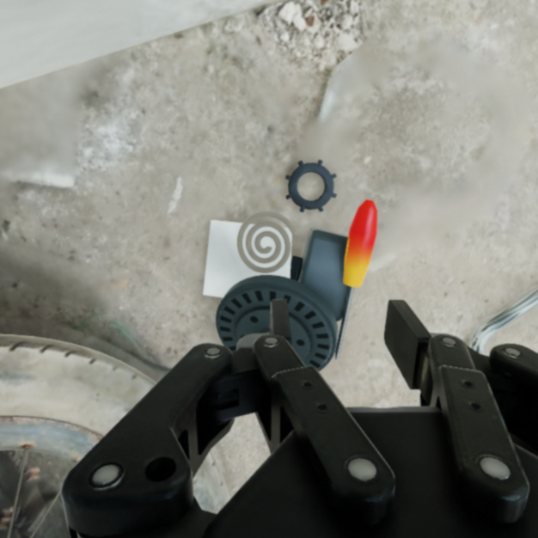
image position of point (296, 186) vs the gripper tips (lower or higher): higher
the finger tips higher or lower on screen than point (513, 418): higher
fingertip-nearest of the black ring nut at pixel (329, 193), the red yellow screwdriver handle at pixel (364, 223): red yellow screwdriver handle
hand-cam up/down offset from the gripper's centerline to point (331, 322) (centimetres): down by 8
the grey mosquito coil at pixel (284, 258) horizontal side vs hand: left
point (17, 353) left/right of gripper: left
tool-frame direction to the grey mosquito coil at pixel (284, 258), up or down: down
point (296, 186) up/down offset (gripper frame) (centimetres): up by 4
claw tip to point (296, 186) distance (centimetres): 23
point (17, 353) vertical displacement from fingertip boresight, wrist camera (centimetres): down by 9
